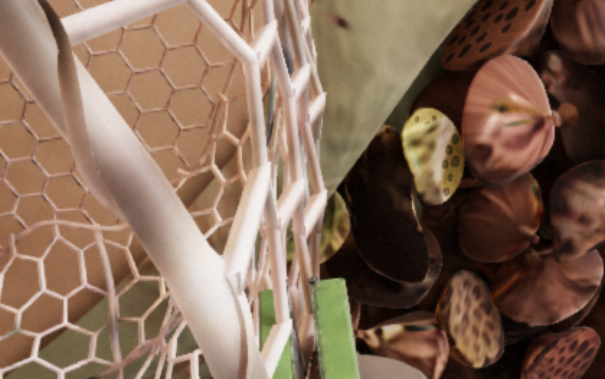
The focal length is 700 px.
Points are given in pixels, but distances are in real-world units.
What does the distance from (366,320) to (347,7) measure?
1.193ft

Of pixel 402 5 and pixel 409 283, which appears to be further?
pixel 409 283

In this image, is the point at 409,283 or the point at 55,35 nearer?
the point at 55,35

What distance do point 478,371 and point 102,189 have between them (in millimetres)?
777

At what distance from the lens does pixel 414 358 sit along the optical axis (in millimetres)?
710

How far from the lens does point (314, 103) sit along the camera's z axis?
0.670ft

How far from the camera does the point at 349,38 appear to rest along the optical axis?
1.968ft

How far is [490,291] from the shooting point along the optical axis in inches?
32.05

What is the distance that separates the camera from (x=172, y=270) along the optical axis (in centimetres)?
9.7

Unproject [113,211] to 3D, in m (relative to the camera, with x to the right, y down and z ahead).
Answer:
(-0.027, 0.003, 0.098)

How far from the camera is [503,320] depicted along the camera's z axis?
780mm

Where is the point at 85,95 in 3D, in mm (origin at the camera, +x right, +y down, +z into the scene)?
(-29, -12, 91)

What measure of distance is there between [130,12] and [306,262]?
3.37 inches

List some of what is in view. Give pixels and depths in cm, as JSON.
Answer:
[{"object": "mesh basket", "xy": [159, 212], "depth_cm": 9.5}]

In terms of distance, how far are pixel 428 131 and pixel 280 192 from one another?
0.506ft

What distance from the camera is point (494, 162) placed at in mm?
640

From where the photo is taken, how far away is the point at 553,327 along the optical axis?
769 mm

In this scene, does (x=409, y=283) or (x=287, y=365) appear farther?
(x=409, y=283)
